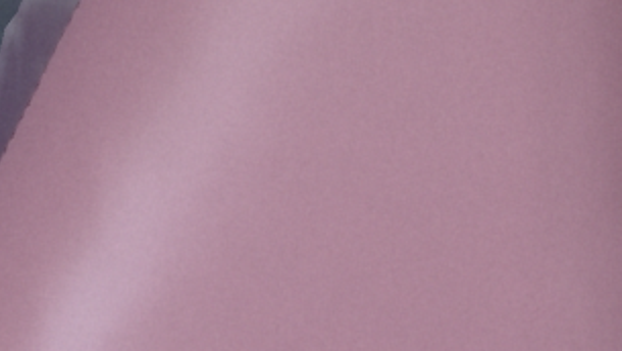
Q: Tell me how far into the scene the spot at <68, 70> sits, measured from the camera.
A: 12.2 centimeters.
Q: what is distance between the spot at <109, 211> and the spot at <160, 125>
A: 0.9 centimeters.
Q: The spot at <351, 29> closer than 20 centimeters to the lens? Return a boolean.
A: True
